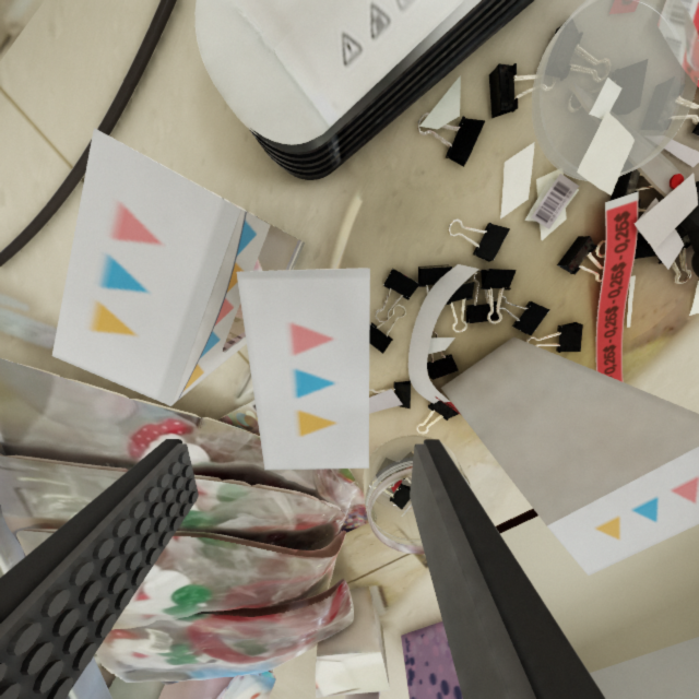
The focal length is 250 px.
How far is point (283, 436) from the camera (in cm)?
10.0
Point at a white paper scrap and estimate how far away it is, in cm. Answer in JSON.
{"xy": [655, 223], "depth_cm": 18.6}
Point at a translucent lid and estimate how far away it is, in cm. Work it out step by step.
Location: (666, 59)
Edges: (532, 90), (695, 90)
Size in the image = 695 - 532 = 163 px
Physical size ≈ 10.7 cm
Depth = focal length · physical size / size in the image = 250 · 10.7 / 163 = 16.4 cm
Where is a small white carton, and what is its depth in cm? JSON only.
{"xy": [360, 658], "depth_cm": 28.4}
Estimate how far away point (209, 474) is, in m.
0.24
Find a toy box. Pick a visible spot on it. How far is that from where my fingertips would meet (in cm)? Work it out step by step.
Where the fingertips would meet: at (307, 453), depth ≈ 8.4 cm
Toy box: at (293, 397), depth ≈ 9.5 cm
Forward = object depth - fingertip depth = 9.5 - 8.4 = 1.1 cm
Right of the fingertips ≈ -0.8 cm
Down from the fingertips ≈ -1.6 cm
Distance = √(forward² + right² + down²) = √(1.1² + (-0.8)² + (-1.6)²) = 2.1 cm
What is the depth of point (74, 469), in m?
0.20
